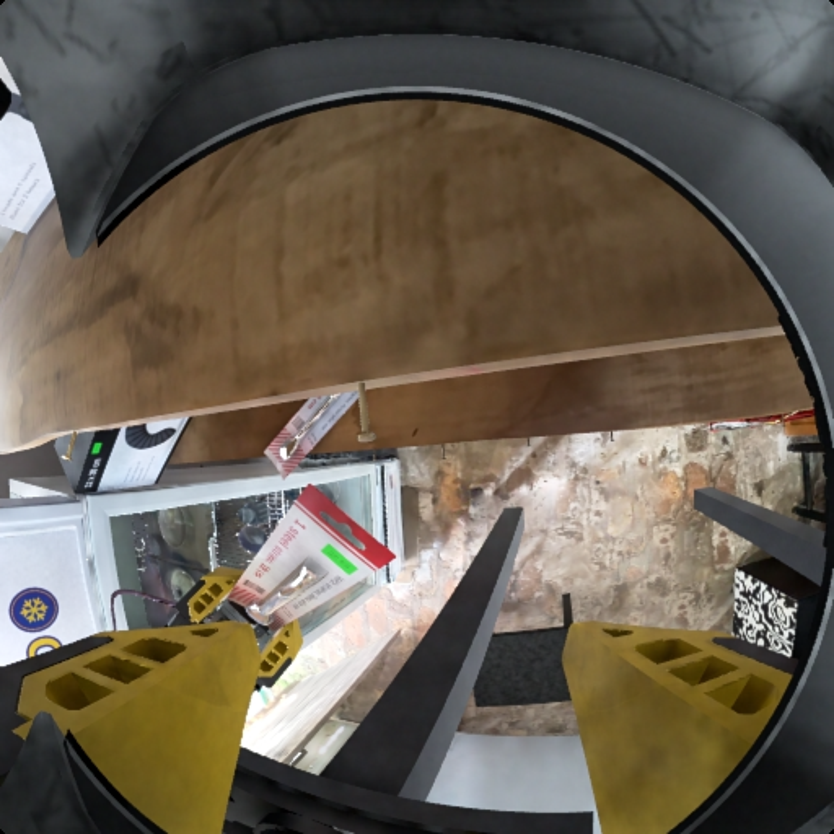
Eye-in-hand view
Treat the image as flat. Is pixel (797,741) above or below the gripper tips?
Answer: Below
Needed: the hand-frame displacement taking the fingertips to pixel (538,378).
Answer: Right: 5.8 inches, up: 0.8 inches, forward: 15.5 inches
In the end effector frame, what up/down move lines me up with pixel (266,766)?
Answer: Down: 4.2 inches
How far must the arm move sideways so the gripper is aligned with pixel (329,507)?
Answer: Left: 1.6 inches
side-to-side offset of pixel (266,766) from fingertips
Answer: Left: 2.6 inches
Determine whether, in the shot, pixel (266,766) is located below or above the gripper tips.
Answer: Below
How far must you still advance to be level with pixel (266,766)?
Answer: 0.7 inches
